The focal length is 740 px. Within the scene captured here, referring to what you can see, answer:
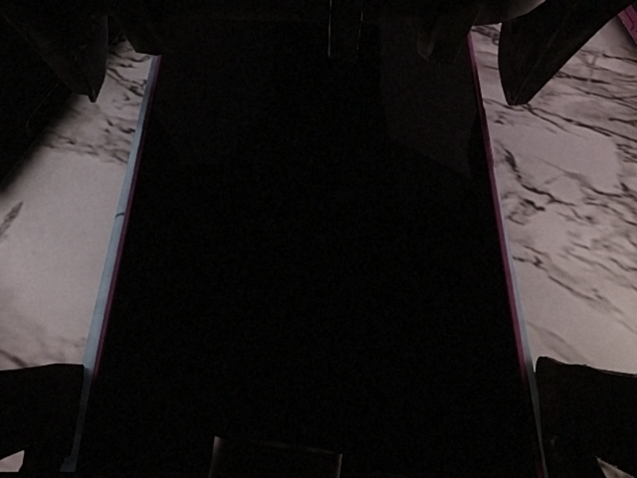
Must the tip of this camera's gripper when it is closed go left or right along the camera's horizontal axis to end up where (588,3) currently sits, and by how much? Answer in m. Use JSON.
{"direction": "right", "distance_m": 0.047}

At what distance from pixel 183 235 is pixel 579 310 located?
0.129 meters

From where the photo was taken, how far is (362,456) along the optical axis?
0.112m

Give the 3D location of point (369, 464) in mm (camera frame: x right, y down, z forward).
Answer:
(8, 34, 111)

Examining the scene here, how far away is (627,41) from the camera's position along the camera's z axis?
303mm

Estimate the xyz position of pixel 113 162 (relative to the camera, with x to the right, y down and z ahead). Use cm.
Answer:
(-6.9, -2.6, 24.9)

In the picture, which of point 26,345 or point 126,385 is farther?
point 26,345

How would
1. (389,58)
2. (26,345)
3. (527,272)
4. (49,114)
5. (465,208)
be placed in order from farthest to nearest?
(49,114)
(527,272)
(26,345)
(389,58)
(465,208)

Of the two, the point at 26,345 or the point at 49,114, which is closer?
the point at 26,345

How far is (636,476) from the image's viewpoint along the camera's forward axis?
0.084 meters

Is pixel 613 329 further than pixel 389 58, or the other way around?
pixel 613 329

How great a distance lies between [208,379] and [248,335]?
1.0 cm

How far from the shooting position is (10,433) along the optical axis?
0.094 meters

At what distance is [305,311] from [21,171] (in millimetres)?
156

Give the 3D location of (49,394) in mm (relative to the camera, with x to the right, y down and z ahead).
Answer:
(-38, 22, 105)

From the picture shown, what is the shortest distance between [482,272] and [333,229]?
0.091 feet

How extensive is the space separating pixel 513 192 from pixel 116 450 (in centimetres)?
16.9

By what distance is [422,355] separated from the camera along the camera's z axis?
0.122 meters

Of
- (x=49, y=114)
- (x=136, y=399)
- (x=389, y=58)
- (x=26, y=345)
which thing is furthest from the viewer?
(x=49, y=114)

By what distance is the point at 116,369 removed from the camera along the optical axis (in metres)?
0.121

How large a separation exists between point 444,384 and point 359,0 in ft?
0.305

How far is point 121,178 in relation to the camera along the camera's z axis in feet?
0.800

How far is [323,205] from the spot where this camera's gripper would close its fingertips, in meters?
0.037

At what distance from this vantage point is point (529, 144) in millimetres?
260

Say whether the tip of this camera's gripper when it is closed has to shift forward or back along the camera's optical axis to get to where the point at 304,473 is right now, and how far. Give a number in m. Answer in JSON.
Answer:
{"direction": "back", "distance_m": 0.101}

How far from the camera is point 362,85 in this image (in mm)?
159

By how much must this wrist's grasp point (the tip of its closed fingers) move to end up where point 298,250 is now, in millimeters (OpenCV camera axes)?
(-2, -26, 8)
